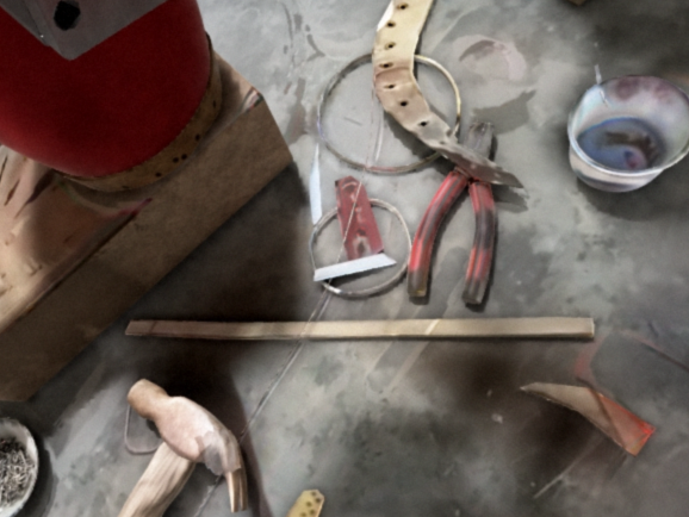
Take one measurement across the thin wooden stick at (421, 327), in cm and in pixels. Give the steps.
True size ≈ 39.8 cm
Edges: (126, 329), (593, 327)
Apparent size = sqrt((593 - 126)^2 + (329 - 327)^2) = 467 px
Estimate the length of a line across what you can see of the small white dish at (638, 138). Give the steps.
True size ≈ 8.7 cm
Edges: (619, 191), (643, 75)
Apparent size = sqrt((643 - 619)^2 + (191 - 75)^2) = 118 px
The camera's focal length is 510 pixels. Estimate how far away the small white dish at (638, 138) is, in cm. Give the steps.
Distance = focal length * true size / apparent size = 510 * 8.7 / 118 = 37.6 cm
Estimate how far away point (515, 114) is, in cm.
44.9
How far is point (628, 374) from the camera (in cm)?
36.8
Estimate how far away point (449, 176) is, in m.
0.43
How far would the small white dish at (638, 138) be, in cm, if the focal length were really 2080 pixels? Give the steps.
Distance = focal length * true size / apparent size = 2080 * 8.7 / 118 = 153.4 cm
